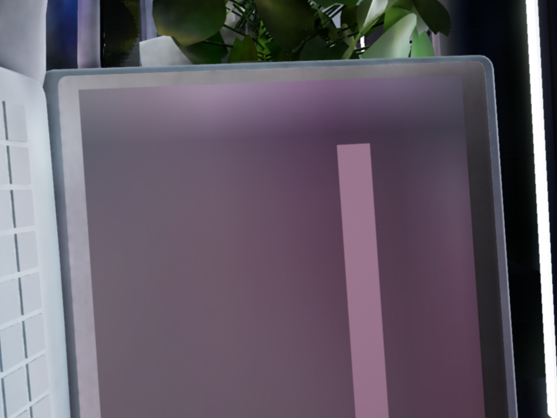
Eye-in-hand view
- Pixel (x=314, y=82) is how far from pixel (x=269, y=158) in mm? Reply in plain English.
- ~47 mm
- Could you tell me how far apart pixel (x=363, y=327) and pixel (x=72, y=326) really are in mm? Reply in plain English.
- It's about 149 mm.
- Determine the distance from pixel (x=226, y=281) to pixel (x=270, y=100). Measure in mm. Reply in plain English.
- 96 mm
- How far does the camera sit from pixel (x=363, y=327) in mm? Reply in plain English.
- Close to 309 mm.
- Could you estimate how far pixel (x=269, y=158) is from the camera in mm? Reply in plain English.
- Approximately 304 mm.
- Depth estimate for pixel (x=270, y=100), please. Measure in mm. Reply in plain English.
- Its depth is about 304 mm.
